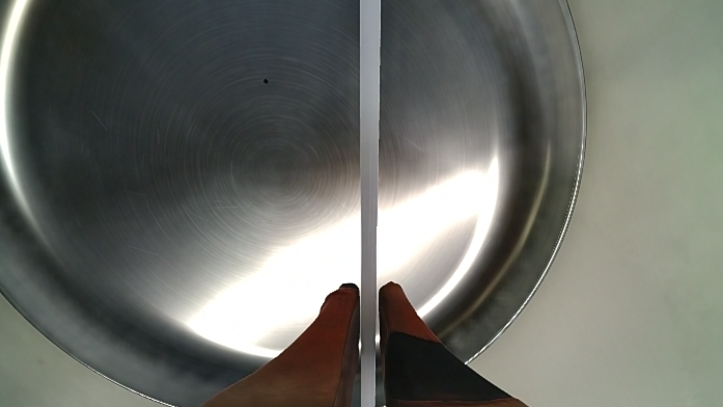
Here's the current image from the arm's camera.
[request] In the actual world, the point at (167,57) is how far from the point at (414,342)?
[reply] 145 mm
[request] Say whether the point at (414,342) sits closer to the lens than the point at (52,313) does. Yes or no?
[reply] yes
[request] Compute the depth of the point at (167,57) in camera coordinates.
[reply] 140 mm
